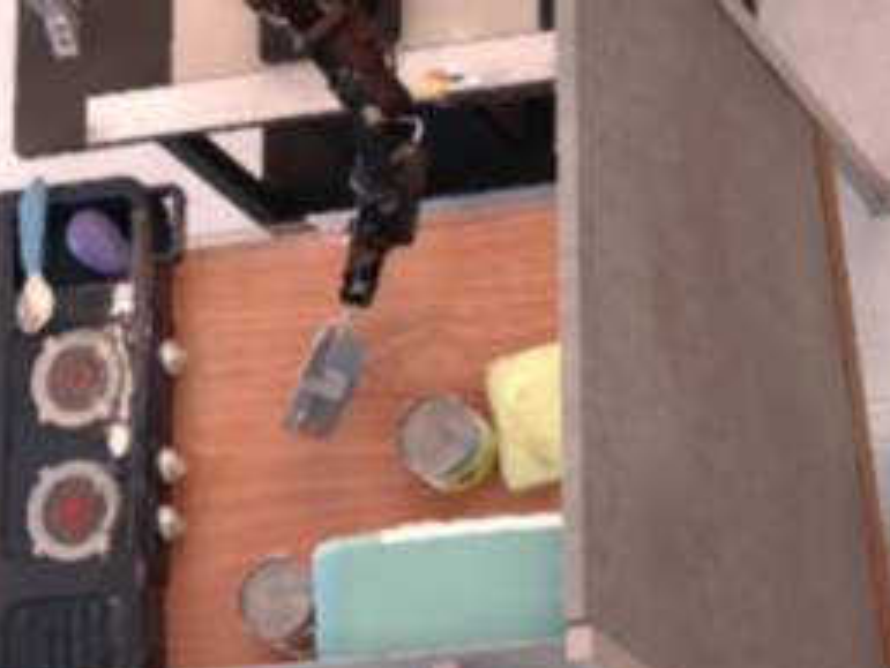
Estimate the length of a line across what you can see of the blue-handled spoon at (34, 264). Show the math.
Actual size ≈ 12.8 cm
Edges: (34, 177), (34, 328)
Size in pixels = 328 - 177 = 151 px
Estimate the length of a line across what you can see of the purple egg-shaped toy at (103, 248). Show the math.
Actual size ≈ 6.4 cm
Edges: (73, 218), (127, 273)
Size in pixels = √((127 - 73)² + (273 - 218)²) = 77 px
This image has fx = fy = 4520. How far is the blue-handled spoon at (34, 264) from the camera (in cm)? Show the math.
Distance from the camera = focal length × actual size / size in pixels = 4520 × 12.8 / 151 = 383.2 cm
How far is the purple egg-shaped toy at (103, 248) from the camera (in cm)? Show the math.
Distance from the camera = focal length × actual size / size in pixels = 4520 × 6.4 / 77 = 375.7 cm
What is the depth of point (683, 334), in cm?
354.2
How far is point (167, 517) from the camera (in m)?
3.610
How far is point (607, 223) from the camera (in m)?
3.381
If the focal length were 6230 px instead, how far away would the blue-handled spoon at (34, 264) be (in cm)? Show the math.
Distance from the camera = focal length × actual size / size in pixels = 6230 × 12.8 / 151 = 528.1 cm
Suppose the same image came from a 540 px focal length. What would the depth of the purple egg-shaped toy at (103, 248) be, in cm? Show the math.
Distance from the camera = focal length × actual size / size in pixels = 540 × 6.4 / 77 = 44.9 cm
